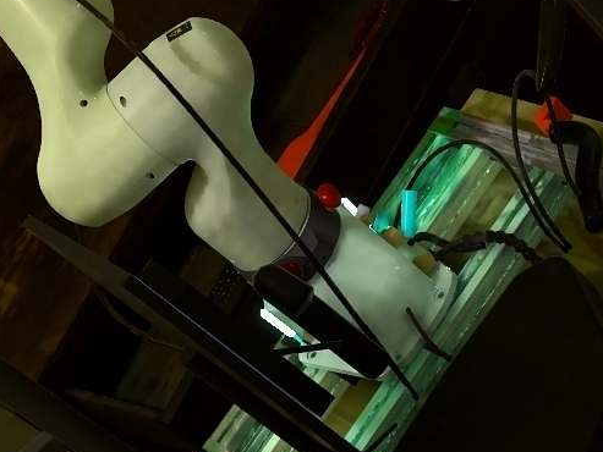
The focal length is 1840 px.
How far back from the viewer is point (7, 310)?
2.337 meters

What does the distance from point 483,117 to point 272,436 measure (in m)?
0.453

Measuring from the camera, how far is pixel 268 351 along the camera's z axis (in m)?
1.789

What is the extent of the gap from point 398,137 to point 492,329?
582mm

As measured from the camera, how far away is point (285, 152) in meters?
2.443

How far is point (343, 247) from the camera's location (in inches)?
75.86

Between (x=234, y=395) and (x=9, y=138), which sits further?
(x=9, y=138)

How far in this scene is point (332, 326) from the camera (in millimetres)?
1790

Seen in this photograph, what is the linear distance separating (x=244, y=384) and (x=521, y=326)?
30.0 centimetres

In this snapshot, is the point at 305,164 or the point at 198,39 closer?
the point at 198,39

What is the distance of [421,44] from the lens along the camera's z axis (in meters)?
2.364

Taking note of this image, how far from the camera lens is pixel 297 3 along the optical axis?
8.786 ft

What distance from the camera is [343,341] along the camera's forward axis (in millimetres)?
1758

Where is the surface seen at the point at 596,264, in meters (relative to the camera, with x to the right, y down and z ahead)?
(0.300, 0.039, 1.871)

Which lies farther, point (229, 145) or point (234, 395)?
point (229, 145)

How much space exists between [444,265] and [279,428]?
31.7 cm

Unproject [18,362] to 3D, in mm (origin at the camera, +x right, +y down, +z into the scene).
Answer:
(-356, 172, 2314)
